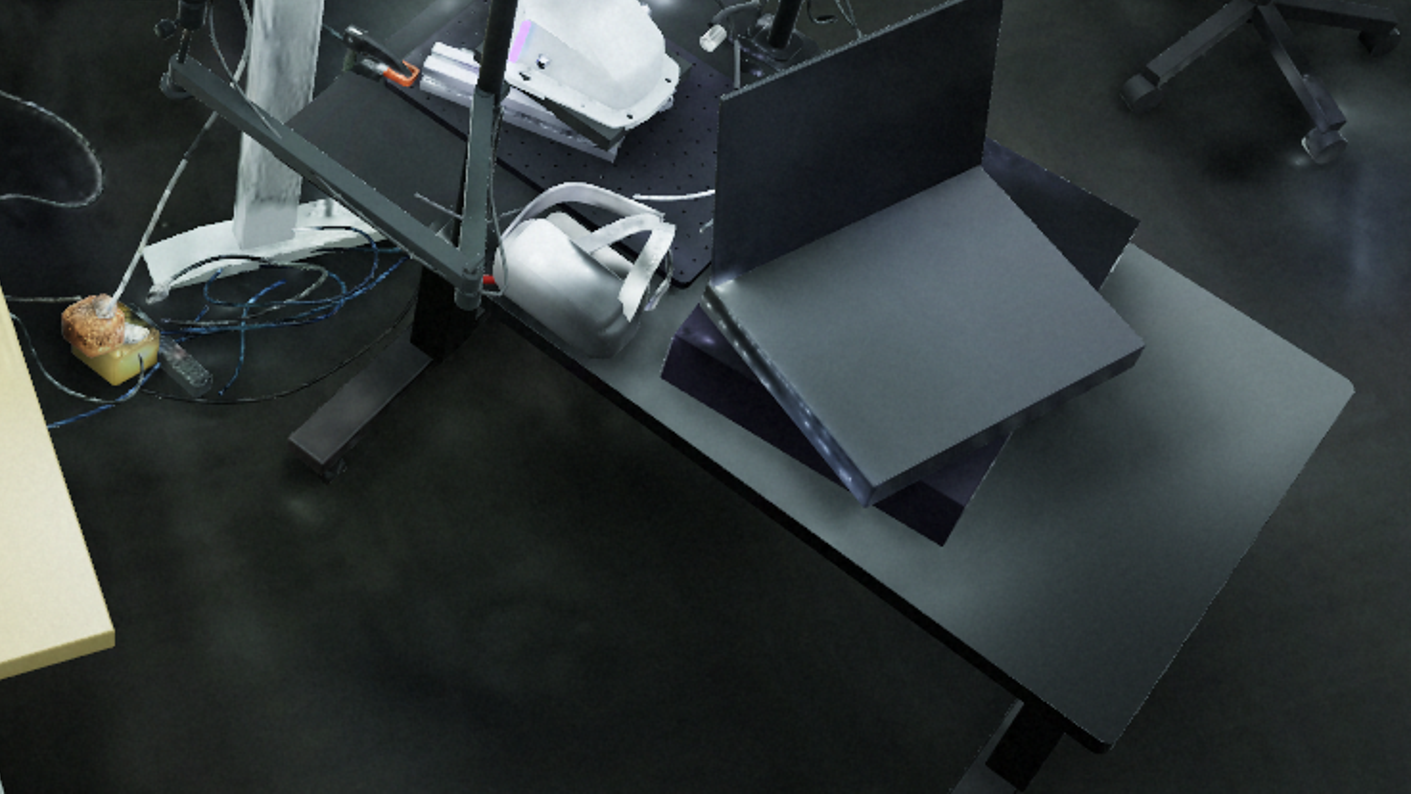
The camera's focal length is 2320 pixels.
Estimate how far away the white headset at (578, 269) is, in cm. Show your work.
True span ≈ 17.7 cm
Endpoints: (540, 321), (632, 199)
Span in pixels = √((632 − 540)² + (321 − 199)²) = 153 px
Depth = focal length × true span ÷ span in pixels = 2320 × 17.7 ÷ 153 = 268.4 cm
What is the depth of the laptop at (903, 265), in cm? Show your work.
True span ≈ 44.2 cm
Endpoints: (816, 57), (979, 446)
Span in pixels = √((979 − 816)² + (446 − 57)²) = 422 px
Depth = focal length × true span ÷ span in pixels = 2320 × 44.2 ÷ 422 = 243.0 cm
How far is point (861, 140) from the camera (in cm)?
251.3
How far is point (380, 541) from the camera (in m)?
3.25
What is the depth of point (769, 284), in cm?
251.7
